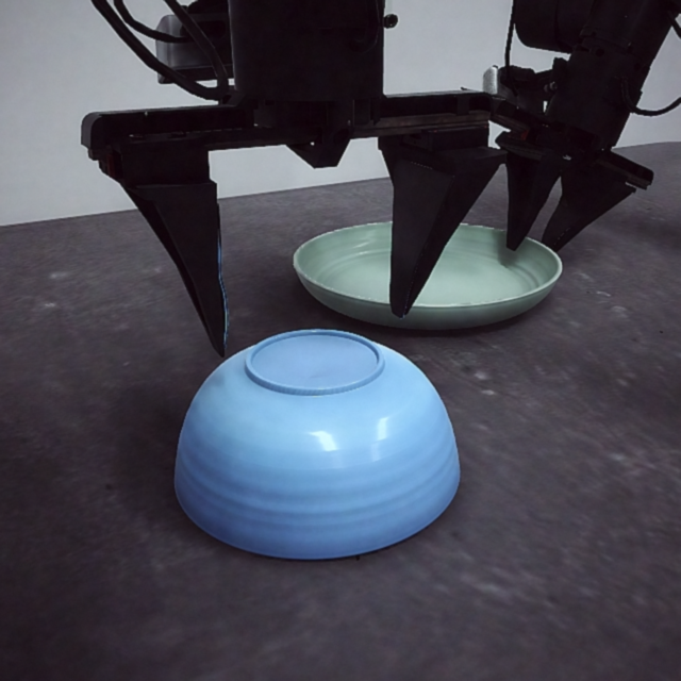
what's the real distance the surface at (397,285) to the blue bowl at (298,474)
3.9 inches
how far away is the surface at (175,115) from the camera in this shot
10.5 inches
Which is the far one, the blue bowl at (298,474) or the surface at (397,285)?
the surface at (397,285)
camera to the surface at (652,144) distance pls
45.2 inches
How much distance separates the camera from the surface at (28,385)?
17.3 inches
